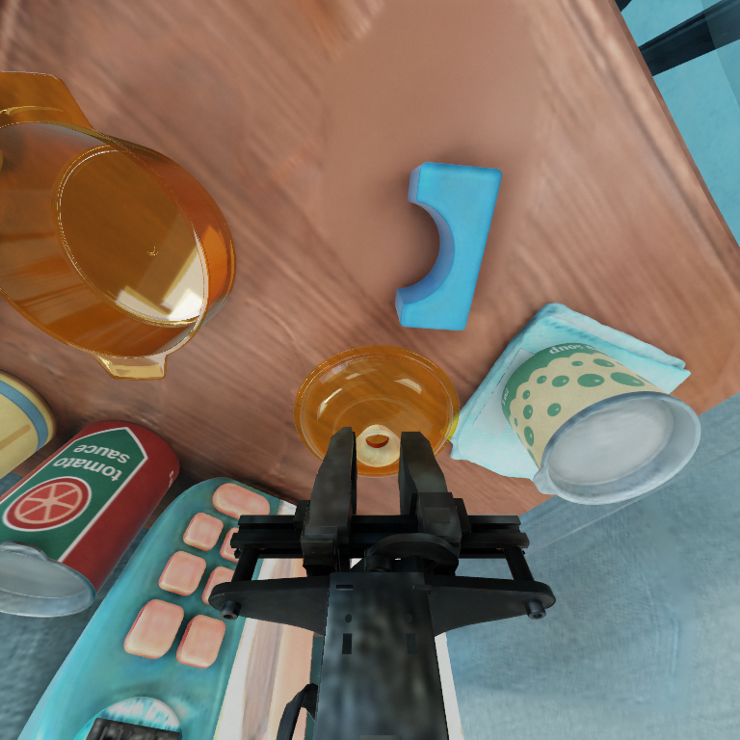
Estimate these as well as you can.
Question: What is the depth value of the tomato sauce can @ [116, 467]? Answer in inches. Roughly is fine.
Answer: 7 inches

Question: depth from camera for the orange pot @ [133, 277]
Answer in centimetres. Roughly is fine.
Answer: 16 centimetres

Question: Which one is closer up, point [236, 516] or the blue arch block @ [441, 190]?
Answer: The blue arch block @ [441, 190]

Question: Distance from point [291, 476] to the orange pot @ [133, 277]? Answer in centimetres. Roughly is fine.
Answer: 16 centimetres

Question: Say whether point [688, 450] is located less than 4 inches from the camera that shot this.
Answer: No

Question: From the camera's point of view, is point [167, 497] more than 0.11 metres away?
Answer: Yes

